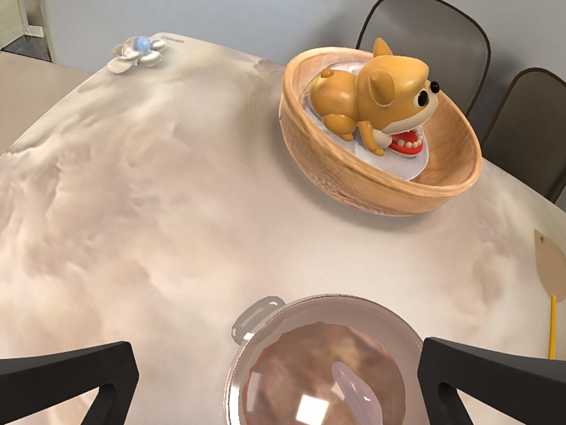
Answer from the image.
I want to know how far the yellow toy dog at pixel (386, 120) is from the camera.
12.2 inches
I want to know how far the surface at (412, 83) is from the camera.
10.9 inches
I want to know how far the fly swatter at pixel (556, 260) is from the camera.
15.2 inches
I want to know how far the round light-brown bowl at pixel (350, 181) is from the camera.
10.9 inches
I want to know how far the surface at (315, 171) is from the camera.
11.6 inches
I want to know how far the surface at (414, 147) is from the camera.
13.8 inches
